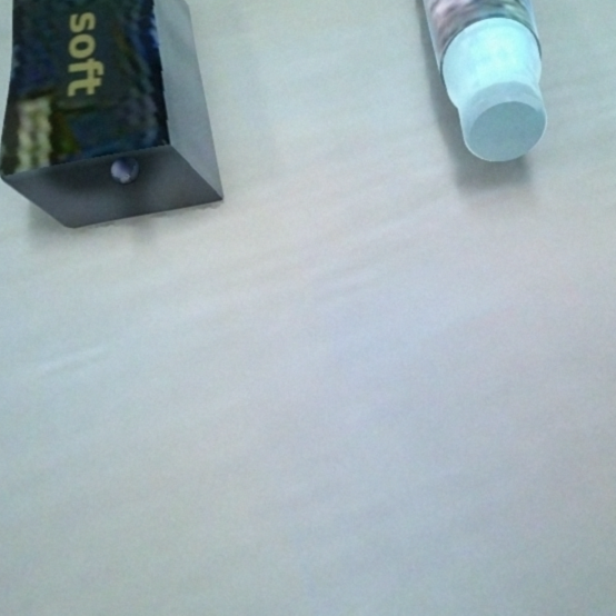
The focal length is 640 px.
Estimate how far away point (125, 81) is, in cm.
20.0
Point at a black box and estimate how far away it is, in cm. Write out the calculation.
Pixel: (135, 116)
Edges: (5, 109), (201, 73)
Span in pixels = sqrt((201 - 5)**2 + (109 - 73)**2) = 199 px
True span ~ 6.4 cm
Depth = focal length * true span / span in pixels = 640 * 6.4 / 199 = 20.6 cm
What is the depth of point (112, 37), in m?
0.21
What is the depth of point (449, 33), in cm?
19.9
